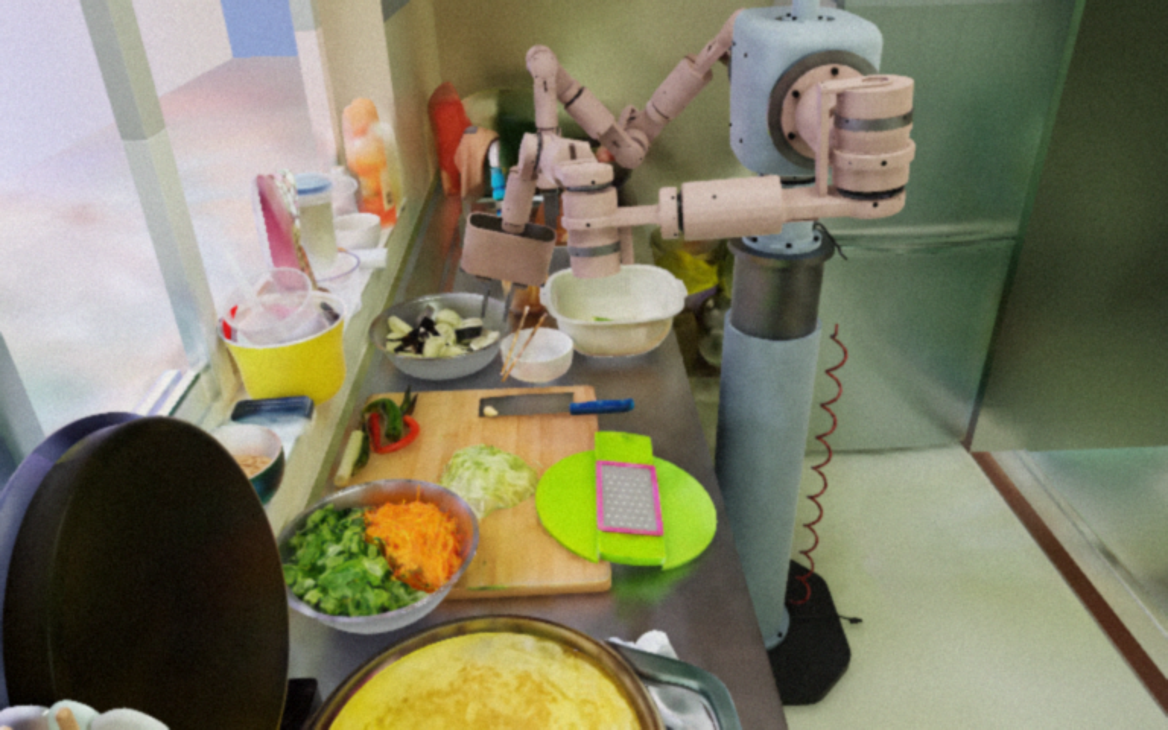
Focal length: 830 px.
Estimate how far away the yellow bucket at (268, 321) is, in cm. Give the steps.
Physical size ≈ 16.6 cm
Edge pixels: (222, 310), (346, 309)
Size in the image = √((346 − 222)² + (310 − 309)²) = 124 px
Distance = focal length × physical size ÷ size in the image = 830 × 16.6 ÷ 124 = 111.1 cm
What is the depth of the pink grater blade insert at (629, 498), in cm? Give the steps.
Physical size ≈ 9.0 cm
Edge pixels: (596, 499), (659, 498)
Size in the image = √((659 − 596)² + (499 − 498)²) = 63 px
Distance = focal length × physical size ÷ size in the image = 830 × 9.0 ÷ 63 = 118.6 cm
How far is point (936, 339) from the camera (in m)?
2.31
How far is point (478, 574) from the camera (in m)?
1.04
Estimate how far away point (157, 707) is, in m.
0.59
